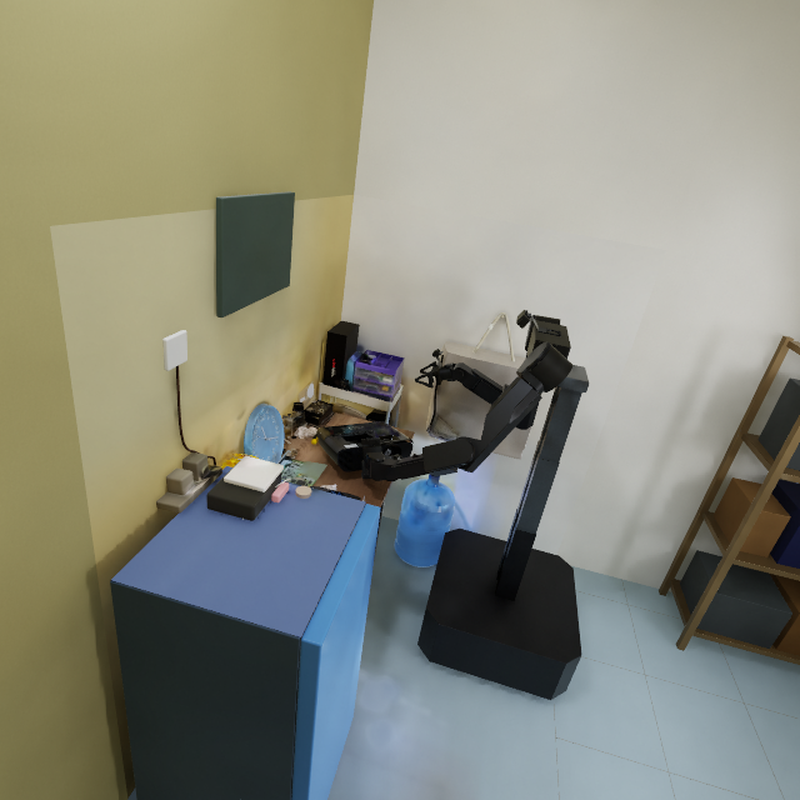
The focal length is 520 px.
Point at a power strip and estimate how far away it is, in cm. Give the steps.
Pixel: (186, 480)
Edges: (160, 508), (207, 461)
Span in the image = sqrt((207 - 160)^2 + (508 - 461)^2) = 66 px
True span: about 16.9 cm
Distance = focal length * true span / span in the image = 520 * 16.9 / 66 = 133.2 cm
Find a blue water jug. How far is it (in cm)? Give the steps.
Pixel: (423, 499)
Edges: (400, 515), (451, 526)
Span in the image = sqrt((451 - 400)^2 + (526 - 515)^2) = 52 px
True span: about 25.3 cm
Distance = focal length * true span / span in the image = 520 * 25.3 / 52 = 253.0 cm
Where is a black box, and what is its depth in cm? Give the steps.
Pixel: (249, 500)
Edges: (217, 483), (271, 498)
Span in the image = sqrt((271 - 217)^2 + (498 - 483)^2) = 56 px
True span: about 14.4 cm
Distance = focal length * true span / span in the image = 520 * 14.4 / 56 = 133.7 cm
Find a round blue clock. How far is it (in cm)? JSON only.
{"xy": [270, 425], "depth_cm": 182.4}
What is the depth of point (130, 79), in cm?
92.5
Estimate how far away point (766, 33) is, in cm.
174.9
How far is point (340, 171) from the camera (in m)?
2.03
